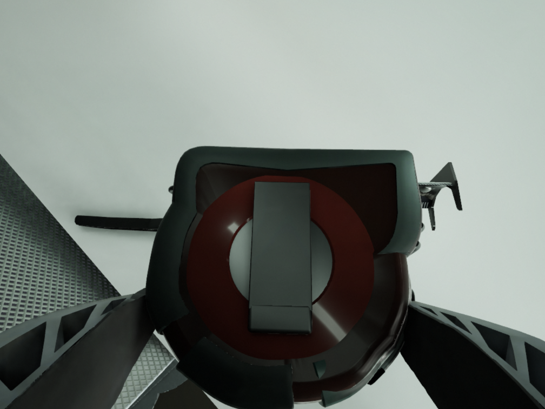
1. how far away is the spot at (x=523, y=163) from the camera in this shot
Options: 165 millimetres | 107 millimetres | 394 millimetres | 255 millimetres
255 millimetres
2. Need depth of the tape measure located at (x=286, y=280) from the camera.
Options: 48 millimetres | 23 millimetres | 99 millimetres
99 millimetres
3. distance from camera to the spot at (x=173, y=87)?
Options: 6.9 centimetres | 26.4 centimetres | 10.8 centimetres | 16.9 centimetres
26.4 centimetres
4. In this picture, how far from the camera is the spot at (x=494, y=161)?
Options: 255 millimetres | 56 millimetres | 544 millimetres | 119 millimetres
255 millimetres
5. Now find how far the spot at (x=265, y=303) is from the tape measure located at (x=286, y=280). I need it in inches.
0.3 inches
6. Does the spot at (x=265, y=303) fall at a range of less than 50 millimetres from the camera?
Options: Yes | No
No
